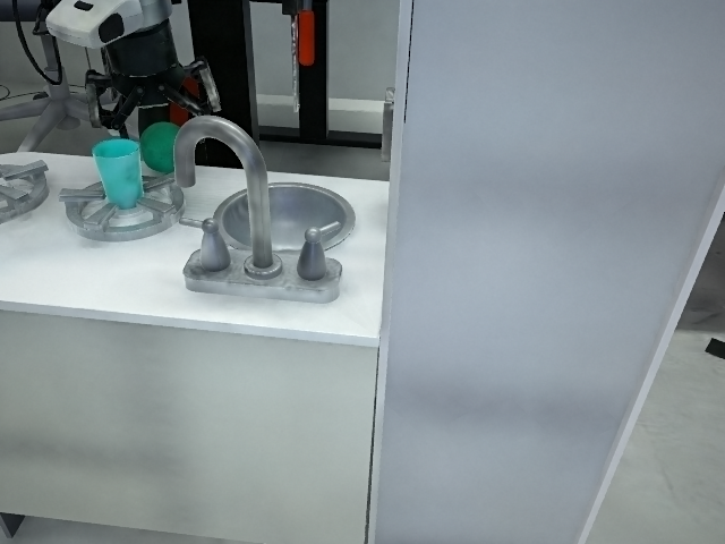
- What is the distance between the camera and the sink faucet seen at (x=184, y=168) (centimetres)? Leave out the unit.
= 60.9
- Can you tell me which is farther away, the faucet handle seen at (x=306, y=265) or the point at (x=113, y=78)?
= point at (x=113, y=78)
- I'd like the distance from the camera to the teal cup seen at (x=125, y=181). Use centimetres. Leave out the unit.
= 71.0
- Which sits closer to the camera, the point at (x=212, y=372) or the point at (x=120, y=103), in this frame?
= point at (x=212, y=372)
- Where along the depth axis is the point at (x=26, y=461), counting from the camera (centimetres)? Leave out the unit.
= 78.2
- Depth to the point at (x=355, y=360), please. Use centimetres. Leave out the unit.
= 62.5
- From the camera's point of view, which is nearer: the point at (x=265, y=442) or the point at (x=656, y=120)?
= point at (x=656, y=120)
